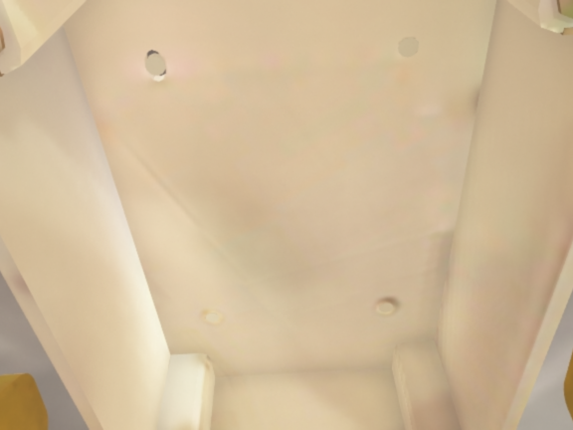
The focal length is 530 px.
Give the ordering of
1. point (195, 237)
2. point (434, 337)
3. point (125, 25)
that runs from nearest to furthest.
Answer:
point (125, 25) → point (195, 237) → point (434, 337)

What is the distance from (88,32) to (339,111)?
0.132 ft

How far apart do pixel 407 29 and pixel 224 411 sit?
0.304 feet

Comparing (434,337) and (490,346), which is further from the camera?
(434,337)

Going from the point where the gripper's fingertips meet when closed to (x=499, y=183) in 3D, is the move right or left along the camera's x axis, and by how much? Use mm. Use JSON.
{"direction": "right", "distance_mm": 30}

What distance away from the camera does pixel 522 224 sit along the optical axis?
73 millimetres

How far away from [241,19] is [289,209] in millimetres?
36

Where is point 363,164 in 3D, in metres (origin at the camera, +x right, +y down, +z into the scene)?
(0.013, -0.009, 0.093)

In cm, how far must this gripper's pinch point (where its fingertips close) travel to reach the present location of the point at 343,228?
2.9

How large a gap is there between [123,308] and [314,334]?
46mm

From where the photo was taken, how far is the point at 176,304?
0.375 ft

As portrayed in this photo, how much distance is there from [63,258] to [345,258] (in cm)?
5.5

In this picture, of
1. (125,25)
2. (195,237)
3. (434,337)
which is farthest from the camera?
(434,337)

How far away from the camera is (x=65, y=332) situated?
0.071 meters

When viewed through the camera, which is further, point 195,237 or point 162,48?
point 195,237

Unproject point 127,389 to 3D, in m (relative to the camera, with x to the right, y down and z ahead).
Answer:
(-0.029, 0.031, 0.095)

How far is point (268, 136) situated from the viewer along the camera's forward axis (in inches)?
3.50

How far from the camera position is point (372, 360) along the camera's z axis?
12.9cm

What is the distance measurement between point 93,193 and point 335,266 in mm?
50

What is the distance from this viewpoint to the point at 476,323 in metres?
0.094

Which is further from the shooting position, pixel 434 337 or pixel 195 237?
pixel 434 337

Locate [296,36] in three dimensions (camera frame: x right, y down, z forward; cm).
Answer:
(0.2, -2.6, 7.8)

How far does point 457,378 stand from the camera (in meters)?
0.108

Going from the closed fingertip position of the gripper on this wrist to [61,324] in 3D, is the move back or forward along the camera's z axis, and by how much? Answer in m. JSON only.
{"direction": "back", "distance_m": 0.023}

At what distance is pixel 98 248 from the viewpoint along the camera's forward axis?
0.279 ft

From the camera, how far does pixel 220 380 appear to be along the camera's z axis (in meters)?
0.131

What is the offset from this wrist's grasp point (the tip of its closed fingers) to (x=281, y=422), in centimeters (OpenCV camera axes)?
(-0.3, 1.9, 2.8)
